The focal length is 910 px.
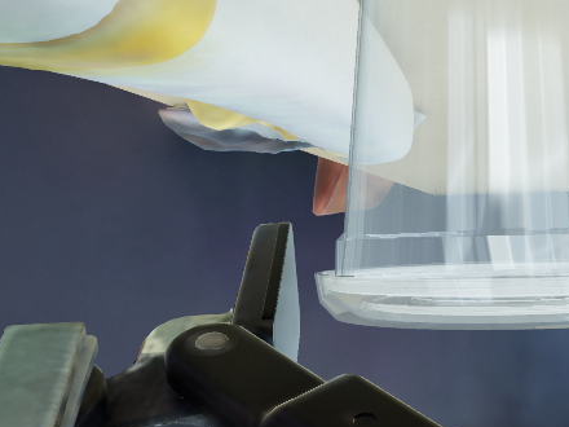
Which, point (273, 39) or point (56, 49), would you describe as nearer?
point (56, 49)

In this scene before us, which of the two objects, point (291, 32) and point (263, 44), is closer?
point (263, 44)

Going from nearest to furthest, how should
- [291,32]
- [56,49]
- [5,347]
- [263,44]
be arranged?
[5,347] → [56,49] → [263,44] → [291,32]

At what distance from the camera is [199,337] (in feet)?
0.377

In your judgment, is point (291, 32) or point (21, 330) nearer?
point (21, 330)

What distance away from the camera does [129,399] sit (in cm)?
11.5

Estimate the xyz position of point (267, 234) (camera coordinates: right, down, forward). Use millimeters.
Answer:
(-3, 4, 149)

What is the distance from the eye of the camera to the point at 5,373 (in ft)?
0.342

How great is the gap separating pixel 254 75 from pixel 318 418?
165mm

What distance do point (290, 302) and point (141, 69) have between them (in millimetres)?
77

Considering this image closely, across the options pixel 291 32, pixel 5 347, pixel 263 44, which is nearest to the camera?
pixel 5 347

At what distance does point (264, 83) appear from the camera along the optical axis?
26.0 cm

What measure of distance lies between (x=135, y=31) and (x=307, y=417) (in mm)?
93

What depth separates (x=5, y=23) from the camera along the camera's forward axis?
0.134m

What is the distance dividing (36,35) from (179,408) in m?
0.069

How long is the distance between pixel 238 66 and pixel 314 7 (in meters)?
0.065

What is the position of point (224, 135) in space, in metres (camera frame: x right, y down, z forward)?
(-0.051, -0.067, 0.784)

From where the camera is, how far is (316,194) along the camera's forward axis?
189.0 centimetres

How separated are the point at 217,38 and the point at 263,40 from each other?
32mm

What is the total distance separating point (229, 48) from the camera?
0.208 m

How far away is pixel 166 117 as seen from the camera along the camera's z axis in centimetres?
72.6

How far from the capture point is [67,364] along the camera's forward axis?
0.346 feet

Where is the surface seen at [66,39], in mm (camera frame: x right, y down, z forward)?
(-36, -29, 153)
